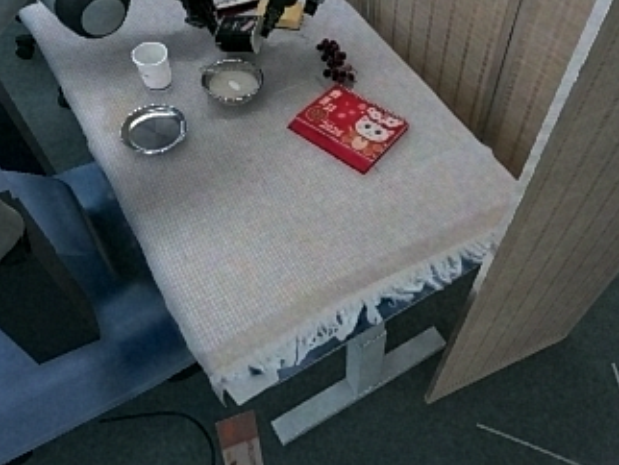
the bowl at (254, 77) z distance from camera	1.40 metres.
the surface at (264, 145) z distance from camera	1.32 metres.
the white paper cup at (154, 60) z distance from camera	1.42 metres.
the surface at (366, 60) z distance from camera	1.46 metres.
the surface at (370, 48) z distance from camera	1.48 metres.
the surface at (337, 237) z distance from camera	1.18 metres.
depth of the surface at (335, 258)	1.15 metres.
